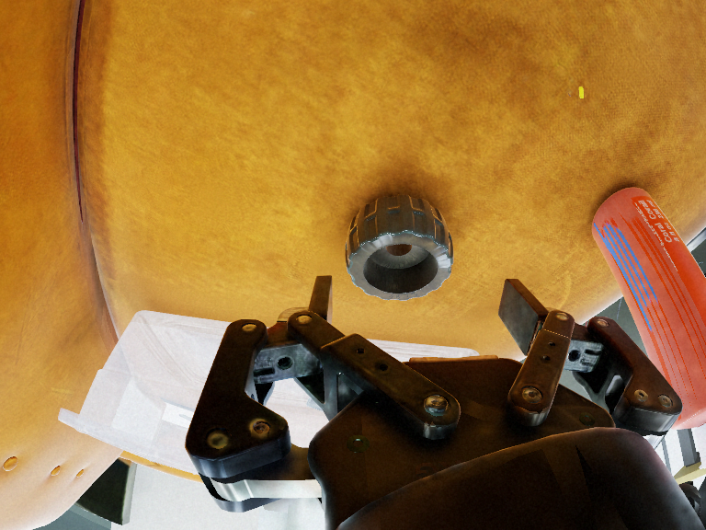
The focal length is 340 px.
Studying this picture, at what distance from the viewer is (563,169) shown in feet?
0.51

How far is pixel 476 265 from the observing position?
0.22 m

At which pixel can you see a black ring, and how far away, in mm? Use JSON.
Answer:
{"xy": [396, 236], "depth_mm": 160}

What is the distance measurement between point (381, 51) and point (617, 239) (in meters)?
0.16

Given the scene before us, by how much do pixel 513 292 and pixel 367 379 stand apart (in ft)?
0.32

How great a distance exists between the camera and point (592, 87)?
119 millimetres

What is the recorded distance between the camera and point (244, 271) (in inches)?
9.22

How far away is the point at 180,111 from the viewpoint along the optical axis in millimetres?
146

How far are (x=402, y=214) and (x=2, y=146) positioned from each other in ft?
0.64

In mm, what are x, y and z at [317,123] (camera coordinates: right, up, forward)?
(-17, 67, 150)

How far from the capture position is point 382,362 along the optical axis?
3.32 inches

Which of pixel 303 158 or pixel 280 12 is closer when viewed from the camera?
pixel 280 12

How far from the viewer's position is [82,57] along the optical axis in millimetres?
124

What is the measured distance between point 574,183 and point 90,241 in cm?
38.3

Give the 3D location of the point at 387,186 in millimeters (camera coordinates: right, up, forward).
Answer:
(18, 42, 175)

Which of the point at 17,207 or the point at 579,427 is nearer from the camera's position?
the point at 579,427

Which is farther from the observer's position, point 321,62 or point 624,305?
point 624,305

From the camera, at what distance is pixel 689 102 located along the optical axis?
0.11 m
